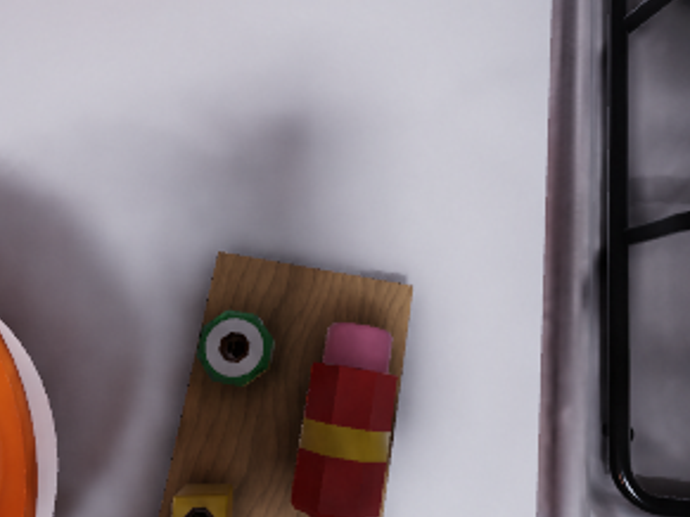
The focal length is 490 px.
| sensor-to-yellow block seen at (x=212, y=499) distance | 0.152 m |
| d(the red cylinder seen at (x=345, y=423), point (x=392, y=292)) | 0.057 m |
| point (x=39, y=22) vs the pink cylinder seen at (x=371, y=342) farther | Point (x=39, y=22) |
| point (x=446, y=463) vs the red cylinder seen at (x=345, y=423) nearer | The red cylinder seen at (x=345, y=423) |
| camera depth of point (x=463, y=17) | 0.229 m |
